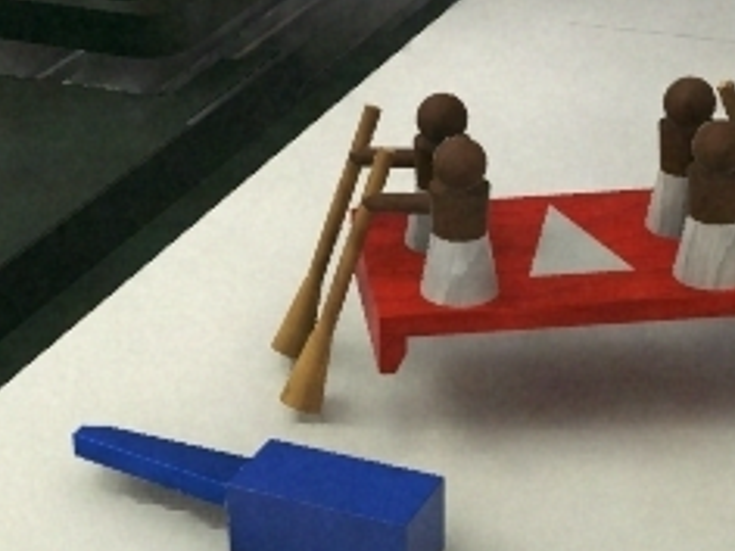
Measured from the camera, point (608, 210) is fourteen inches away.
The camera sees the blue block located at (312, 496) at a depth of eleven inches.
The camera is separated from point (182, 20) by eighteen inches.
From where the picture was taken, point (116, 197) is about sixteen inches away.
